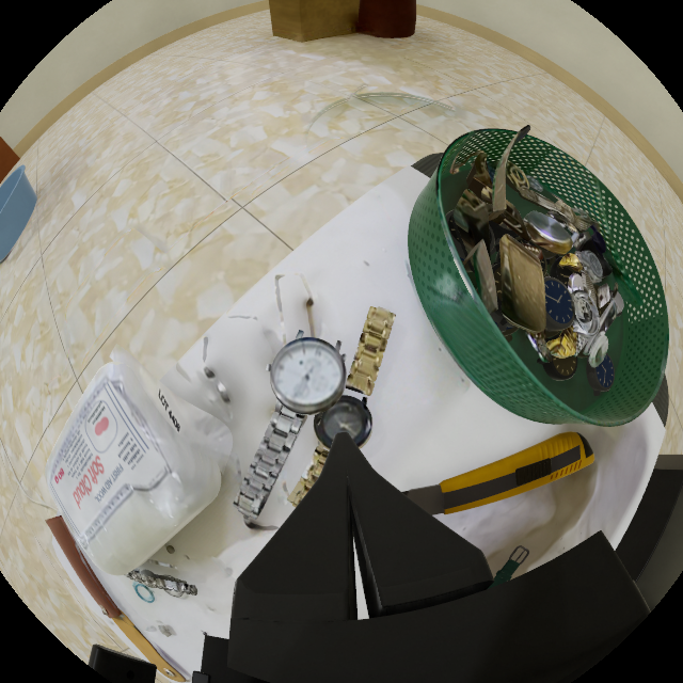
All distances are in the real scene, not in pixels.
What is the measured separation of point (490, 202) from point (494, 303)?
8.9cm

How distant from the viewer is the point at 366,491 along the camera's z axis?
0.062m

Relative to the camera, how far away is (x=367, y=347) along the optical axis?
0.518ft

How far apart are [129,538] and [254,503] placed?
0.077 m

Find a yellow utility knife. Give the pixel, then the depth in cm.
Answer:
(454, 490), 13.5 cm

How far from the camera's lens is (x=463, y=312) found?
0.422 feet

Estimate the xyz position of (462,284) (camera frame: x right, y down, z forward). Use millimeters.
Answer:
(56, -26, 121)

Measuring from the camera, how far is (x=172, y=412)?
0.127 metres

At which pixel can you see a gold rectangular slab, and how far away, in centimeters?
(514, 303), 12.7 centimeters

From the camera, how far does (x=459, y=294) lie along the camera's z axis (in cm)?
12.6

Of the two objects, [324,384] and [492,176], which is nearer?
[324,384]

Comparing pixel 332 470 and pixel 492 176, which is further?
pixel 492 176

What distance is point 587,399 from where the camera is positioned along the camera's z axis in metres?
0.156

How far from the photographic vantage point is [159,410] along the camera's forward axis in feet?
0.404

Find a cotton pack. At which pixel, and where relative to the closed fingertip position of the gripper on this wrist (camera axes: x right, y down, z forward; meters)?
[113, 461], offset (-0.118, 0.021, -0.005)

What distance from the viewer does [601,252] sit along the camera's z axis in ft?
0.582

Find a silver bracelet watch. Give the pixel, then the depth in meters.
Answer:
[306, 382], 0.140 meters

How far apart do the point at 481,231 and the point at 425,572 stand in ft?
0.547

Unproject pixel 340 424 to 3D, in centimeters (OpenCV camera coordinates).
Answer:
(0.0, 4.3, 14.4)

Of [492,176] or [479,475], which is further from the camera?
[492,176]

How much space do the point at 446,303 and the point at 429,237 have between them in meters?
0.038
